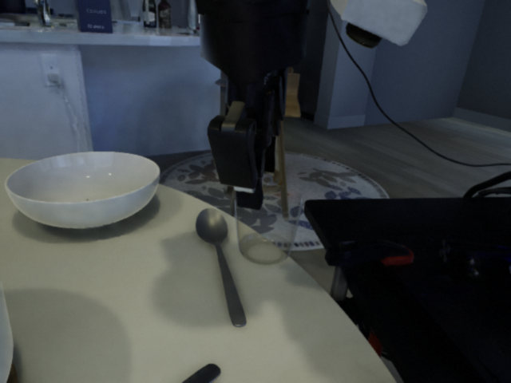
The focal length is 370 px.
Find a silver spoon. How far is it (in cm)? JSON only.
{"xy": [214, 222], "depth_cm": 47.0}
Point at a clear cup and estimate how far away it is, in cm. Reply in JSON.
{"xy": [272, 230], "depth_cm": 37.9}
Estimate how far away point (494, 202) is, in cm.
63.9
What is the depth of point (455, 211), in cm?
59.7
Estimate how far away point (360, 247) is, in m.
0.404
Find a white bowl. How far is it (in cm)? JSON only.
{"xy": [62, 195], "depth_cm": 50.9}
